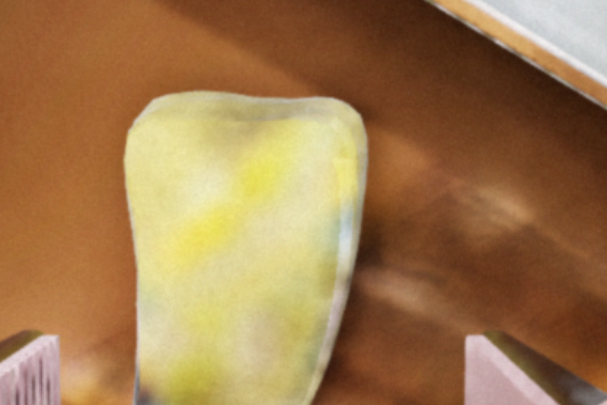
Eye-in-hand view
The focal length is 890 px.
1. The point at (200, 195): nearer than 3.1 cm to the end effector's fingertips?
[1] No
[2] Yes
[1] No
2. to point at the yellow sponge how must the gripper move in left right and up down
0.7 cm to the left, 1.3 cm up
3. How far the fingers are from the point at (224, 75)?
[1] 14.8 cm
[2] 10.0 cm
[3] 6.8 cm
[2] 10.0 cm
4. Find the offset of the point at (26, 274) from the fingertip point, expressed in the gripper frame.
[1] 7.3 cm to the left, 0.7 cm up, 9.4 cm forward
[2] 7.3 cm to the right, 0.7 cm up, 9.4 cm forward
[1] 7.3 cm to the left, 0.7 cm up, 9.4 cm forward
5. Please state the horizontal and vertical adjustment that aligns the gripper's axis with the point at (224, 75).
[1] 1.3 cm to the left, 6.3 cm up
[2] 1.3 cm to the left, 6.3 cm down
[1] 1.3 cm to the left, 6.3 cm up
